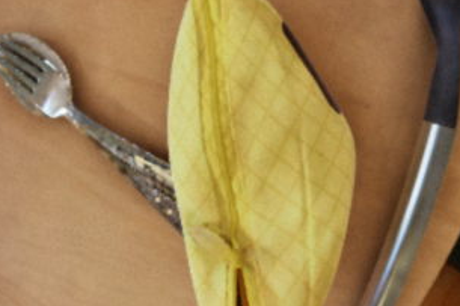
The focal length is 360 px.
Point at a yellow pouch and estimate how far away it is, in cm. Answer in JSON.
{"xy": [248, 110], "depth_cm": 14.4}
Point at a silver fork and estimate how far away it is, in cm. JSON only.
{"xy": [52, 85], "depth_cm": 18.8}
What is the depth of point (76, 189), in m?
0.205
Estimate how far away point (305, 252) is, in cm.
15.0
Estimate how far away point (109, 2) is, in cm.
19.0
